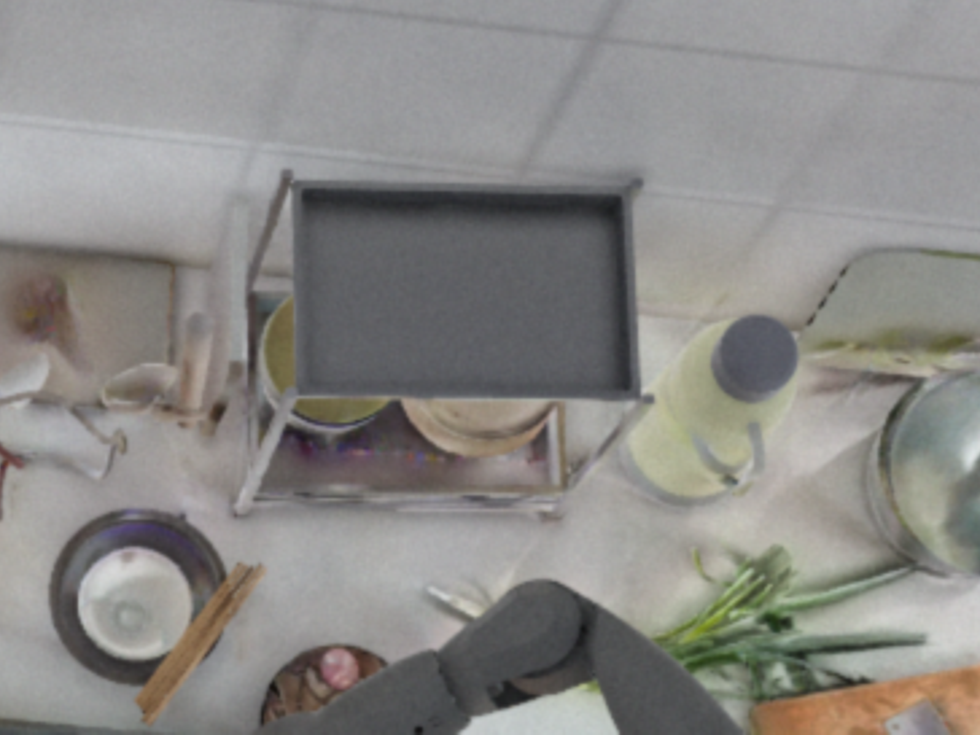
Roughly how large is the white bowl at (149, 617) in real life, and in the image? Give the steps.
Real size ≈ 13.1 cm
Edges: (94, 563), (174, 643)
Size in the image = √((174 − 94)² + (643 − 563)²) = 113 px
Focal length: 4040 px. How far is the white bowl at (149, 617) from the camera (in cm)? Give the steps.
Distance from the camera = focal length × real size ÷ size in the image = 4040 × 13.1 ÷ 113 = 468.4 cm
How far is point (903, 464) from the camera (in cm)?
486.9
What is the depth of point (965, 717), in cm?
486.2
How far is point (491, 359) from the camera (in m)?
4.424
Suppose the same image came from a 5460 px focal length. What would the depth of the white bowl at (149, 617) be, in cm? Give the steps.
Distance from the camera = focal length × real size ÷ size in the image = 5460 × 13.1 ÷ 113 = 633.0 cm
